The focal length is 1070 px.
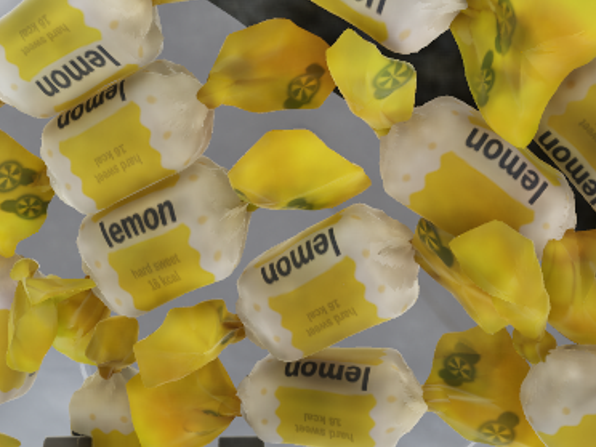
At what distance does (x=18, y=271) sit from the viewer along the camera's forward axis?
0.150 m

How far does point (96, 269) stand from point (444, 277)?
0.151ft

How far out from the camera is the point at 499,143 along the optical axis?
13.2cm

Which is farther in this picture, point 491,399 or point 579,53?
point 491,399

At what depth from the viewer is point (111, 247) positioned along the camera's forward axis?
14.3 cm

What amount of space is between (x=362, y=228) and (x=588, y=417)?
36mm

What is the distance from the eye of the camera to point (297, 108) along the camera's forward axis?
0.142m

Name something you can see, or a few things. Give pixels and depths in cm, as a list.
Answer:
- sweet (95, 412): 15.3 cm

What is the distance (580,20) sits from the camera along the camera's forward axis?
123mm

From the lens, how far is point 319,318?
0.459 ft

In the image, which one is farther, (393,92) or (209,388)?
(209,388)

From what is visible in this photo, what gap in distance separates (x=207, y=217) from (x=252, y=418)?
0.030 metres

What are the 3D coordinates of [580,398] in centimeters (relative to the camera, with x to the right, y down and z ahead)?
(3.4, 2.1, 13.6)

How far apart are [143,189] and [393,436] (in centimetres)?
4.7

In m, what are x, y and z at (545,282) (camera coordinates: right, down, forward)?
(0.031, 0.007, 0.138)

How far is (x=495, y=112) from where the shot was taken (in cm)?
13.0

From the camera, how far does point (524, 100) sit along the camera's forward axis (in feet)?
0.422
